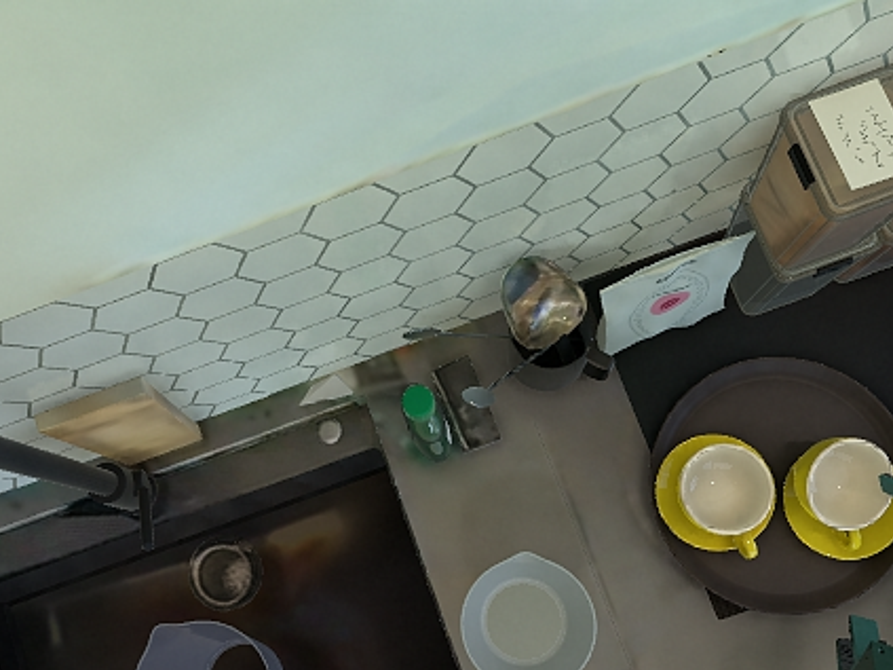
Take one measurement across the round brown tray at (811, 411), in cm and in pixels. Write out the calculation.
Actual size ≈ 27.8 cm
Edges: (776, 357), (776, 615)
Size in pixels = 615 - 357 = 258 px
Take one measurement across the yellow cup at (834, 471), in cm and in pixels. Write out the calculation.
Actual size ≈ 9.9 cm
Edges: (810, 447), (880, 516)
Size in pixels = sqrt((880 - 810)^2 + (516 - 447)^2) = 98 px
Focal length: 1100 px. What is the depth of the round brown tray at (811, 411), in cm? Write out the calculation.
Distance from the camera = focal length * actual size / size in pixels = 1100 * 27.8 / 258 = 118.5 cm
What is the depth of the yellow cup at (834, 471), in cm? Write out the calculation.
Distance from the camera = focal length * actual size / size in pixels = 1100 * 9.9 / 98 = 111.1 cm
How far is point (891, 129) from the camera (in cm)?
88.5
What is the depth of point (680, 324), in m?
1.231
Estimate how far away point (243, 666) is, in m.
1.439
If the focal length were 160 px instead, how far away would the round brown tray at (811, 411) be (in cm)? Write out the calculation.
Distance from the camera = focal length * actual size / size in pixels = 160 * 27.8 / 258 = 17.2 cm
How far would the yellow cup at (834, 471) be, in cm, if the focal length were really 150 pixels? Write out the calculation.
Distance from the camera = focal length * actual size / size in pixels = 150 * 9.9 / 98 = 15.2 cm
